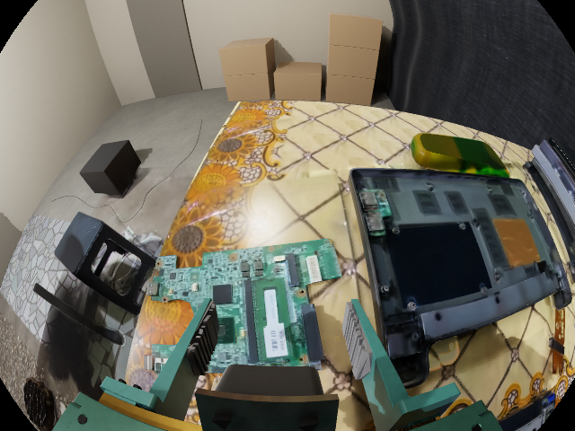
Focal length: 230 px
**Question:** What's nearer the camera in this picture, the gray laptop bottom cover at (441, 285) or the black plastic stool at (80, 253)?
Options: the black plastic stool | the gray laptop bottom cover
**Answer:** the gray laptop bottom cover

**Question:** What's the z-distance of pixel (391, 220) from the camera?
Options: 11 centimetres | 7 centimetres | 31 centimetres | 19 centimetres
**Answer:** 19 centimetres

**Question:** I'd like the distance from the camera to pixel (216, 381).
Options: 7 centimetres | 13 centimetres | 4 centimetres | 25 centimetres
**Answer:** 13 centimetres

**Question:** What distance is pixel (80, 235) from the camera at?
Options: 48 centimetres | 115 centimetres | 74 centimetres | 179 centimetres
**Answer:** 74 centimetres

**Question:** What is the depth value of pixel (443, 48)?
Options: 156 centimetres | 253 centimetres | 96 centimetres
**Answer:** 96 centimetres

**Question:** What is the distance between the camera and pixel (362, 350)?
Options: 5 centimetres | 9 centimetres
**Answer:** 9 centimetres

